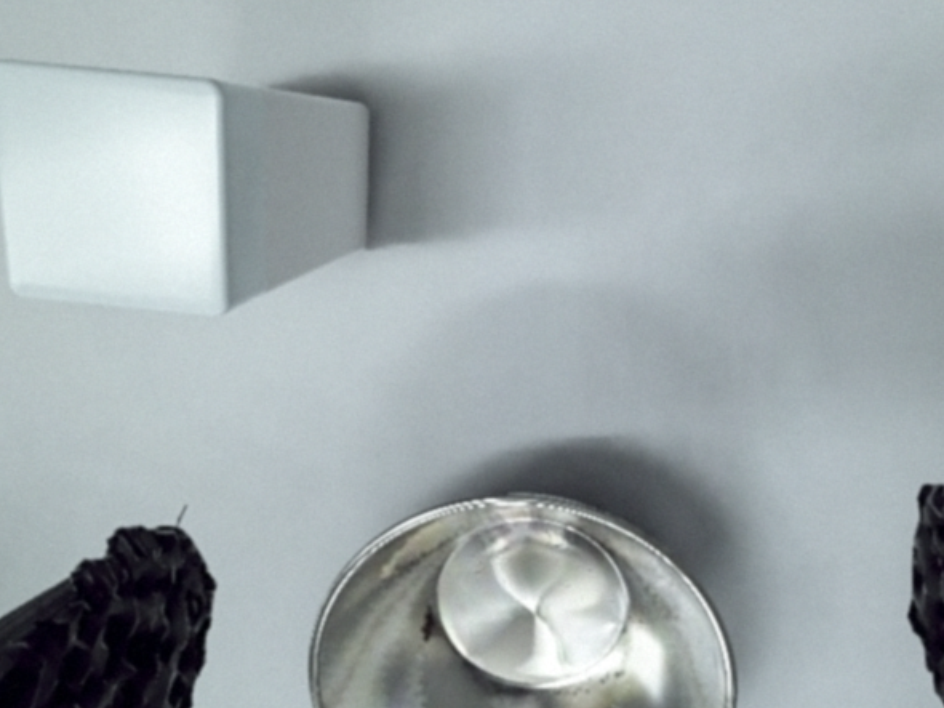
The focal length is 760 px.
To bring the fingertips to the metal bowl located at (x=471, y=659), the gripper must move 1 inch to the left, 10 inches down and 7 inches forward.
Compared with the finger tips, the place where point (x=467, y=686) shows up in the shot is lower.
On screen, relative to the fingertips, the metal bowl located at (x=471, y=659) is lower.
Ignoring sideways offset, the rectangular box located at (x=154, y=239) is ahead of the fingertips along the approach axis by 4 inches.
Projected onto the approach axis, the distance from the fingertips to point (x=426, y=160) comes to 9 inches.
